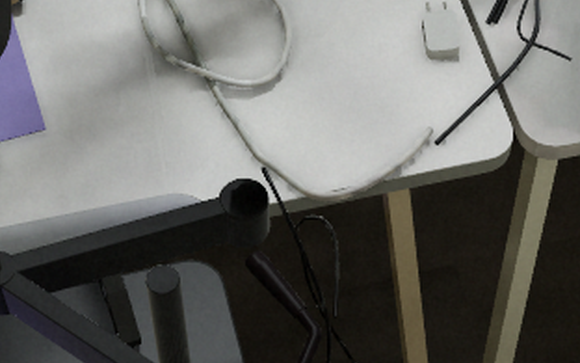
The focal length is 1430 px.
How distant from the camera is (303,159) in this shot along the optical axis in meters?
1.46

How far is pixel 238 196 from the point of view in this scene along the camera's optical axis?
118.6 centimetres

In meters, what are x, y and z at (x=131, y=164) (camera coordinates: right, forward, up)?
(-0.162, 1.461, 0.017)

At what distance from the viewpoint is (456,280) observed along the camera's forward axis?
7.263 ft

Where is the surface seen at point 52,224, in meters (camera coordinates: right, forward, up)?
(-0.234, 1.423, -0.042)

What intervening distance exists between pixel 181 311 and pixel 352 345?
1.20 metres

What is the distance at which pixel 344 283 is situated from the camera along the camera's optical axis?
2211mm

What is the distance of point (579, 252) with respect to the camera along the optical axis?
2.24 m

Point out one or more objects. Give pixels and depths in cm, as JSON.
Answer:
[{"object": "white cable", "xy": [224, 107], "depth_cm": 149.0}]

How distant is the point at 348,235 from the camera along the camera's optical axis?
2259 millimetres

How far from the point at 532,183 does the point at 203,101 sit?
448 millimetres

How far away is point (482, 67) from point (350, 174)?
199 millimetres

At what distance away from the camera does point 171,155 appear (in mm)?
1467

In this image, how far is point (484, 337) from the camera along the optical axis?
215.9 centimetres
